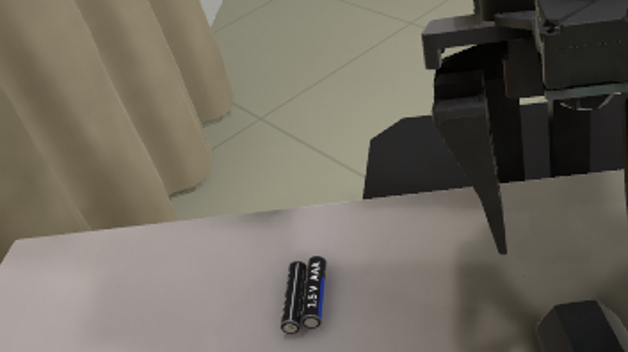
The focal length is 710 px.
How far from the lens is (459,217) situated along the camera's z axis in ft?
1.33

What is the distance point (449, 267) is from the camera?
0.38 m

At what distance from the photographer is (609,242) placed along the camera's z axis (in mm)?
363

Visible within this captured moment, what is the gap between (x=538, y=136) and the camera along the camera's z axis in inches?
50.45

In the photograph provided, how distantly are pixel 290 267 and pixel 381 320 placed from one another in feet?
0.20

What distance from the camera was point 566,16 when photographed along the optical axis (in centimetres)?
18.4

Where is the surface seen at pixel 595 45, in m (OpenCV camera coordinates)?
(0.074, -0.034, 0.183)

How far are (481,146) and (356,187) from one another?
142.1cm

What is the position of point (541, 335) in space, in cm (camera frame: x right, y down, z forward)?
(10.4, 7.3, 31.9)

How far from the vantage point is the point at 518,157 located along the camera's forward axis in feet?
3.38

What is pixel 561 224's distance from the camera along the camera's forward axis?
0.38 metres

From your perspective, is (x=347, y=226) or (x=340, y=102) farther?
(x=340, y=102)

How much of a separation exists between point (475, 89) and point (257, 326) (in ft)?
0.58

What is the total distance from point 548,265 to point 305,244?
139 mm

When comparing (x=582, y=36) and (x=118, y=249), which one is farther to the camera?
(x=118, y=249)

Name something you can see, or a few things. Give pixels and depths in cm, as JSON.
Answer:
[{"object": "black battery cover", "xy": [587, 333], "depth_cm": 29.4}]

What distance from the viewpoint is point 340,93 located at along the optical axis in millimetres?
2034

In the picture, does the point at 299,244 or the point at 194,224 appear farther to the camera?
the point at 194,224
